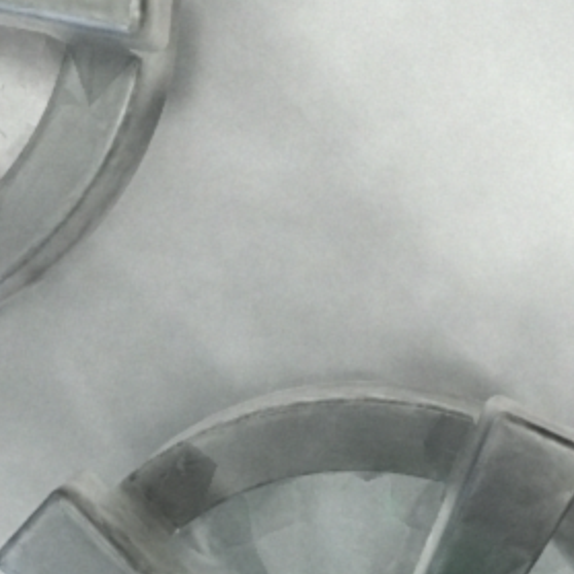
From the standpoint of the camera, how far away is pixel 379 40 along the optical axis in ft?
0.409

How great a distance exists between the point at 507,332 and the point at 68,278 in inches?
3.26

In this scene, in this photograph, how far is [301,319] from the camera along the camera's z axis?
132 mm

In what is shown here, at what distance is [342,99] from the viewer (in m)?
0.127

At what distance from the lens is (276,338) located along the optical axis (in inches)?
5.24

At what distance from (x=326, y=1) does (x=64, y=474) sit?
0.102 m

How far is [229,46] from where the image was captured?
0.130m

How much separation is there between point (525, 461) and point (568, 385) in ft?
0.097

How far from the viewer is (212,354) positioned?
13.6 centimetres

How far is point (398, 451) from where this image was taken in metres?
0.118

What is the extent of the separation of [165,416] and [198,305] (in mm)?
23

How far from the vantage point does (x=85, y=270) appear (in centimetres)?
13.9

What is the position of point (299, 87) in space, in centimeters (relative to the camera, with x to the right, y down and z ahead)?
(0.3, -3.6, 12.8)

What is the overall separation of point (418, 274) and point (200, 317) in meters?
0.042

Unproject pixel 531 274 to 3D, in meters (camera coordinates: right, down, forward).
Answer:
(0.045, -0.002, 0.122)

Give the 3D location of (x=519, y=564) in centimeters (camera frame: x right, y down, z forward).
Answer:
(3.5, 4.2, 10.1)

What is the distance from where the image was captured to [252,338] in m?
0.134
